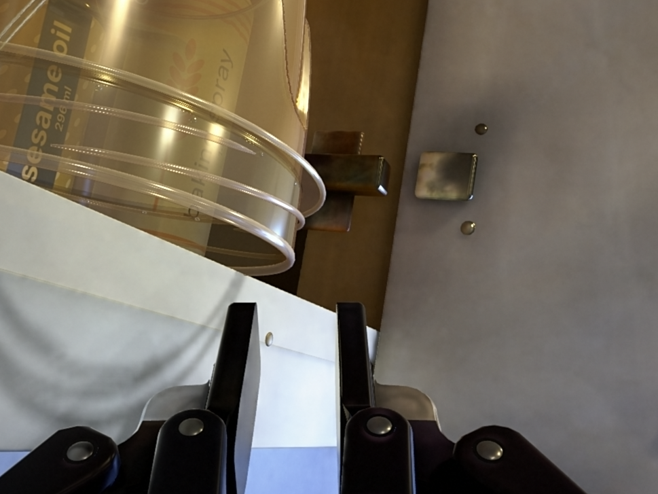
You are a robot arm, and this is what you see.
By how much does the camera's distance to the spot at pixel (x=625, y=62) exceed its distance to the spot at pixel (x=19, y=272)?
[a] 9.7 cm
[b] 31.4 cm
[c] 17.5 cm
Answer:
[c] 17.5 cm
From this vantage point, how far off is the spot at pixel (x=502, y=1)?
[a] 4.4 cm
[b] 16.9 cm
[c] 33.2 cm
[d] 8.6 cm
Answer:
[c] 33.2 cm
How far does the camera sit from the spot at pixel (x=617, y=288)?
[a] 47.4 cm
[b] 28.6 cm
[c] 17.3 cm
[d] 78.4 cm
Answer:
[b] 28.6 cm
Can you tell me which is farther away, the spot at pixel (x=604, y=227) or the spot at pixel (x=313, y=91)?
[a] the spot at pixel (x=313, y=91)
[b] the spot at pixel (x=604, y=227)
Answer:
[a] the spot at pixel (x=313, y=91)
